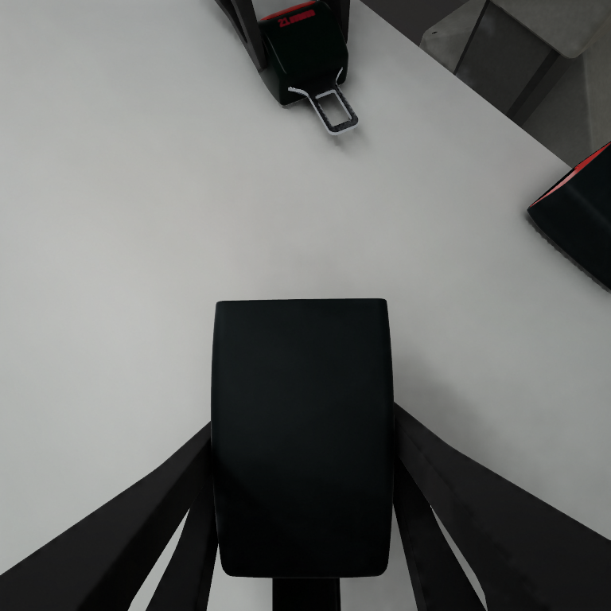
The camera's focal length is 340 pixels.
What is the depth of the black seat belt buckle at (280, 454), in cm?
8.5
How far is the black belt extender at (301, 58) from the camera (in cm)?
19.5
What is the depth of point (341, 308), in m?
0.091
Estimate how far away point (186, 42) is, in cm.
22.9
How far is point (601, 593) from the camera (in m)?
0.038
